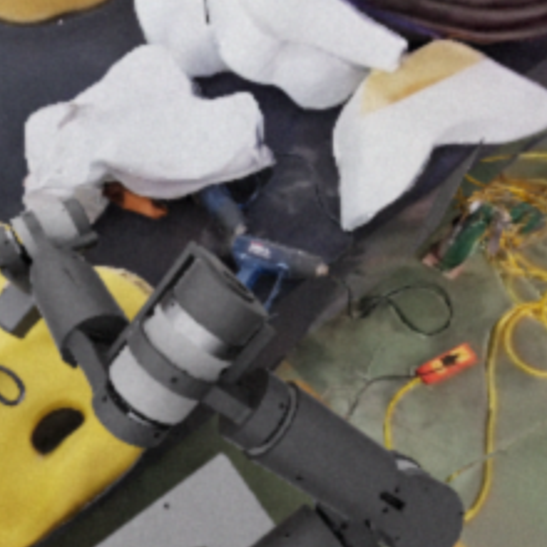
i need the depth for the white foam sheet at pixel [426, 88]
Give it in m. Roughly is fine. Tell me briefly.
1.18 m.
Give me the range from the camera to the white crumpled cover at pixel [125, 130]. Give it in m. Roughly is fine. Tell me briefly.
1.10 m, roughly.
How far back from the lens is point [473, 287]? Give it in m. Roughly is fine. Tell me briefly.
About 1.38 m from the camera.
Please tell me the depth of point [259, 152] as seen from the camera. Give it in m. Roughly is fine. Tell me briefly.
Maybe 1.05 m.
Would you say point [389, 108] lies more than 0.6 m from where the camera is? (Y/N)
Y
Which is further off, point [170, 242] or point [304, 473]? Tell me briefly.
Looks like point [170, 242].
